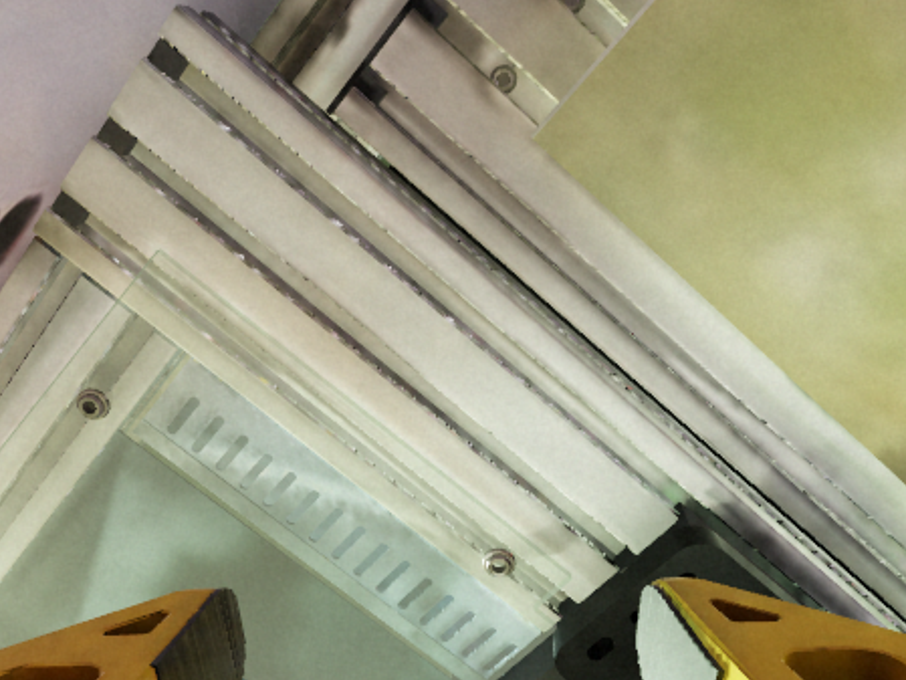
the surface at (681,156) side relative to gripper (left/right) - Right.
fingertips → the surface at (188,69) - 194 millimeters.
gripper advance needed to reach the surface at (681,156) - 144 millimeters.
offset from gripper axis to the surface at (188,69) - Left: 77 millimeters and up: 57 millimeters.
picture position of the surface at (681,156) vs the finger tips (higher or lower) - Higher.
